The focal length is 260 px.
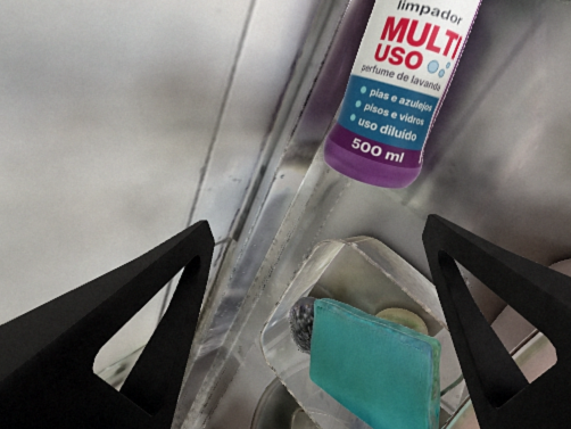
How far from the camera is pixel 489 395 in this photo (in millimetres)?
75

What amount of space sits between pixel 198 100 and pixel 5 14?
78 mm

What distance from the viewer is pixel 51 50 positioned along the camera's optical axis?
4.07 inches

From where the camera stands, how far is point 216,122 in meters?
0.177

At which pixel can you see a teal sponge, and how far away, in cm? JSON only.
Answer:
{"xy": [357, 341], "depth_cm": 20.2}

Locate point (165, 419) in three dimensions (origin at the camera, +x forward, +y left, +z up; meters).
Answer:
(0.090, 0.035, -0.062)

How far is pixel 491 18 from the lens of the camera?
0.141 metres

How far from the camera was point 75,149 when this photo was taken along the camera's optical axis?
0.435ft

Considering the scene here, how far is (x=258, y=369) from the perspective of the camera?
396mm

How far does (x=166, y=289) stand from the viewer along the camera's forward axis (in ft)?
0.906

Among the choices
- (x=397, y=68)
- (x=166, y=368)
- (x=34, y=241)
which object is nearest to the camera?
(x=166, y=368)

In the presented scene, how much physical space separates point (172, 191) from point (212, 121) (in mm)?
58

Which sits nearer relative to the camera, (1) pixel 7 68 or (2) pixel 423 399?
(1) pixel 7 68

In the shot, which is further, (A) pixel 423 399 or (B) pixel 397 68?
(A) pixel 423 399

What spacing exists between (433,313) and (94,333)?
166 mm

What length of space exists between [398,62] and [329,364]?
0.231 metres

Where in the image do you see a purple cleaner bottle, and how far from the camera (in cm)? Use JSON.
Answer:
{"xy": [400, 79], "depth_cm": 12.5}

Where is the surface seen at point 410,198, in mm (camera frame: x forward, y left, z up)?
(202, -107, 15)

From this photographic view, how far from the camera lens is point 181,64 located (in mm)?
136
